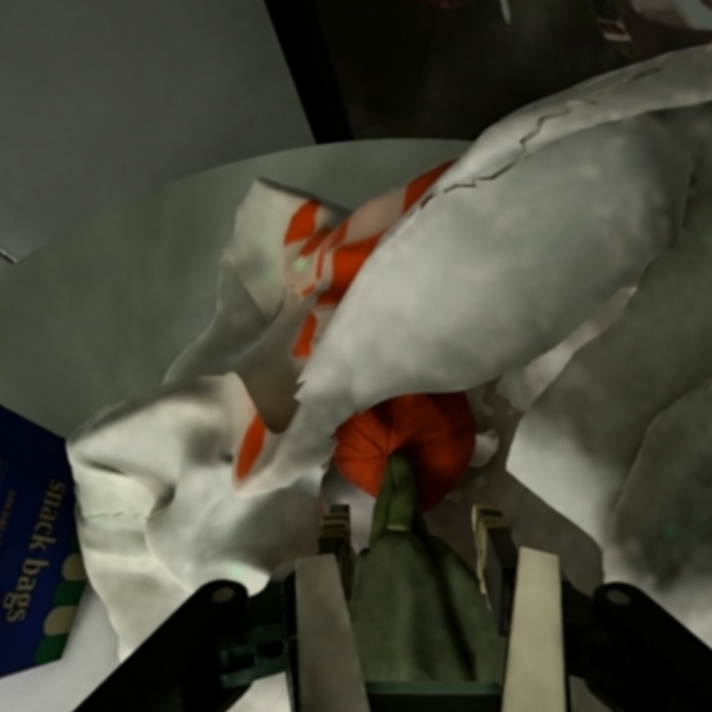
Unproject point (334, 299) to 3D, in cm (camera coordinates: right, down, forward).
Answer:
(-0.7, -2.0, 16.4)

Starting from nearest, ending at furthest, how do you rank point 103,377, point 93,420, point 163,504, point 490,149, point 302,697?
point 302,697
point 490,149
point 163,504
point 93,420
point 103,377

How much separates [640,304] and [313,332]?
11.0 centimetres

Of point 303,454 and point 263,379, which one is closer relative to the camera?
point 303,454

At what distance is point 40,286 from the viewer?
17.12 inches

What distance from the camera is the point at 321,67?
1.67 metres

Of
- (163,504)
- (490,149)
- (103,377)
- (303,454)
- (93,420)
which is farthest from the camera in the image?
(103,377)

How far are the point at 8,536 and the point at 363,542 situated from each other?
0.19 meters

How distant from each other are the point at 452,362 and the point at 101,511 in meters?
0.23

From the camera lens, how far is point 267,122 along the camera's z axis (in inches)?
52.71

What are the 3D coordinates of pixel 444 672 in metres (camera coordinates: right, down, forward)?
(0.036, 0.127, 0.170)

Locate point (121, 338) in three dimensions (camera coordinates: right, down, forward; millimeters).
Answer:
(-190, -14, 383)

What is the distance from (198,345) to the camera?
0.901 ft

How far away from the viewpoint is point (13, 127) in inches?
28.87

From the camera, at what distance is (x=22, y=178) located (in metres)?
0.75

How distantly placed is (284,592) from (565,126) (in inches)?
4.91

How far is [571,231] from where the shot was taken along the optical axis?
0.09 m

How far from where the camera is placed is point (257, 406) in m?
0.18

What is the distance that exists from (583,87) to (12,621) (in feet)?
1.11

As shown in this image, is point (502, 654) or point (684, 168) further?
point (502, 654)

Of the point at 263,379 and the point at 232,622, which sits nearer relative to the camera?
the point at 232,622

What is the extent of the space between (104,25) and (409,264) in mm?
1025

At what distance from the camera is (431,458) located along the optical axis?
214 millimetres
